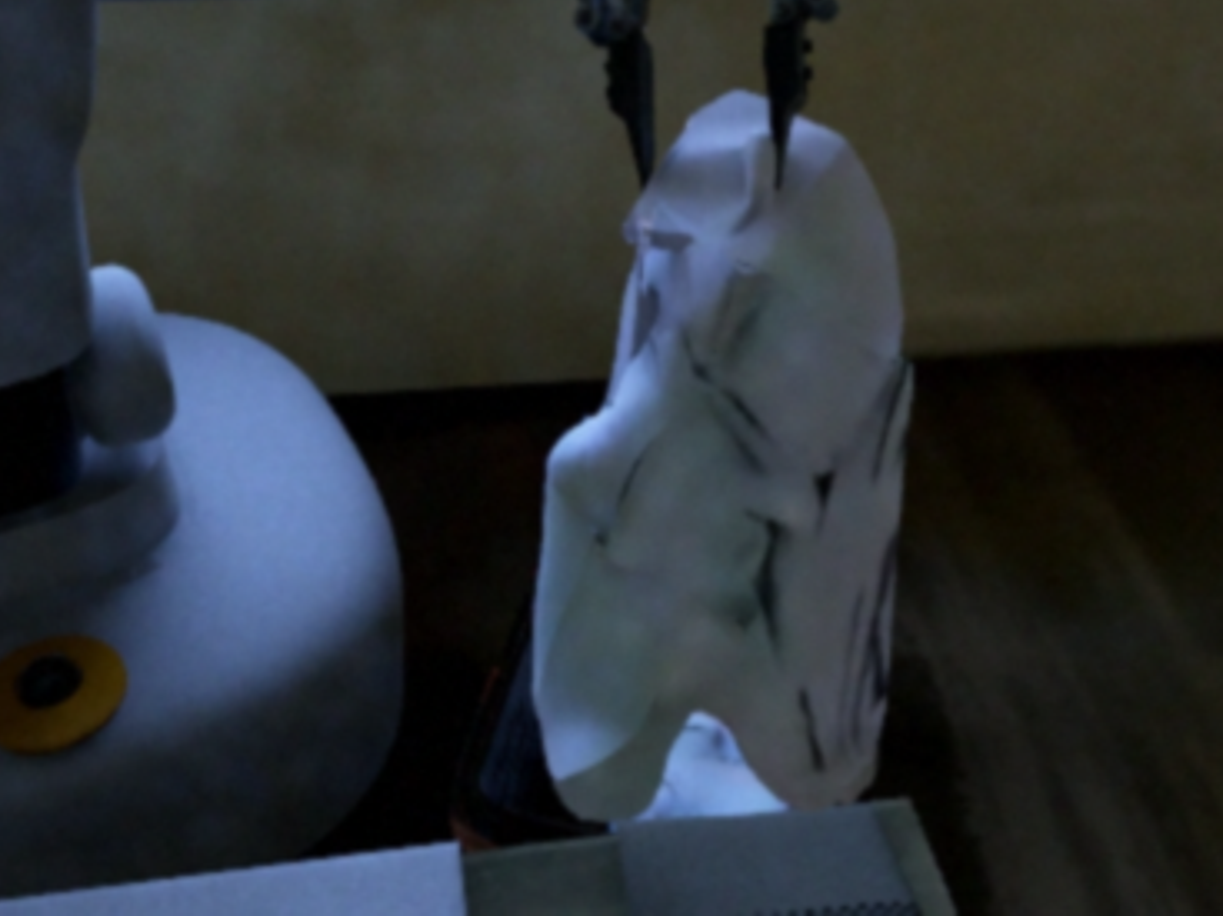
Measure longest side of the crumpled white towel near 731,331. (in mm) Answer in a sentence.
The true length of the crumpled white towel near 731,331, not its pixel size, is 242 millimeters.
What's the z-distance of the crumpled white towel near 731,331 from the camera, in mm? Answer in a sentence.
Measured from the camera, the crumpled white towel near 731,331 is 502 millimeters away.
